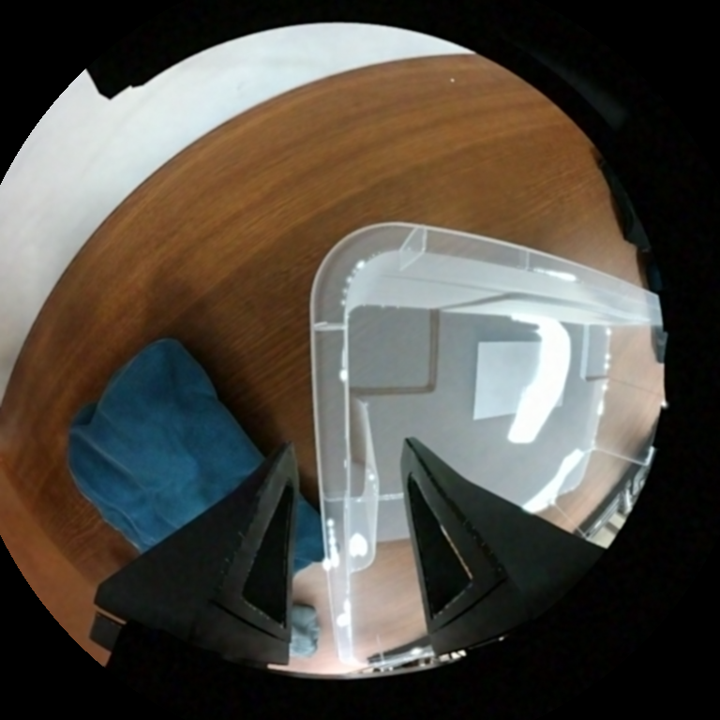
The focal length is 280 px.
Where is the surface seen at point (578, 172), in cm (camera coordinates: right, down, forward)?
(29.5, -25.2, 22.6)

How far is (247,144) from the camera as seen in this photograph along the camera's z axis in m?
0.177

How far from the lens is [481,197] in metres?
0.213

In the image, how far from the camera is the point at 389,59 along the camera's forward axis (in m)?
0.174

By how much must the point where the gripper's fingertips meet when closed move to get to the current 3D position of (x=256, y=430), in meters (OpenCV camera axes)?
(-0.083, 0.024, 0.116)

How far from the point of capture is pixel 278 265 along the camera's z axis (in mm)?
199

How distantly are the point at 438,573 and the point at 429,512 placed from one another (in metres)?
0.021

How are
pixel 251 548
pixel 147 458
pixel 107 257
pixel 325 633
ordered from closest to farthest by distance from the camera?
pixel 251 548
pixel 147 458
pixel 107 257
pixel 325 633

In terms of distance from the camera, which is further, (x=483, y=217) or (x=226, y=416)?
(x=483, y=217)

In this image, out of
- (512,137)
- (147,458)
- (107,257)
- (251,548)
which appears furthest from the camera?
(512,137)

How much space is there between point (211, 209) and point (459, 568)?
10.75 inches

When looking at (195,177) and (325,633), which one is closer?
(195,177)

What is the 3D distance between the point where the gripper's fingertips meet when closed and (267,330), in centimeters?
13.9

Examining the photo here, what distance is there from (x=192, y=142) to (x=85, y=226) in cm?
13.2

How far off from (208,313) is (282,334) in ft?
0.212

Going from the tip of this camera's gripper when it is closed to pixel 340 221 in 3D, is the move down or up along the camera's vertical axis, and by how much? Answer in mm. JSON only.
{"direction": "up", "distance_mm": 145}

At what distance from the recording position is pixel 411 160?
0.656ft

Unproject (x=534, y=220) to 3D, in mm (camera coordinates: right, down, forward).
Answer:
(185, -147, 225)

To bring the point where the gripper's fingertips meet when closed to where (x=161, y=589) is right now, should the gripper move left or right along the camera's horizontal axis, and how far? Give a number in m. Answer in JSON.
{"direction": "left", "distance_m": 0.026}

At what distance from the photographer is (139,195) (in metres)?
0.167

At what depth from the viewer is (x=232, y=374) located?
0.206 m

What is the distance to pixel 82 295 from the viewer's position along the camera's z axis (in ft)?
0.557

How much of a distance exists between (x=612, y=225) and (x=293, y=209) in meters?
0.427

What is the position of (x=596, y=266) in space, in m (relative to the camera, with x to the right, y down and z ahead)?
(0.301, -0.119, 0.245)

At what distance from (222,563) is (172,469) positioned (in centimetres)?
16.1

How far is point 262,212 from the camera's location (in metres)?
0.191

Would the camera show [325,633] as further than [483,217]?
Yes
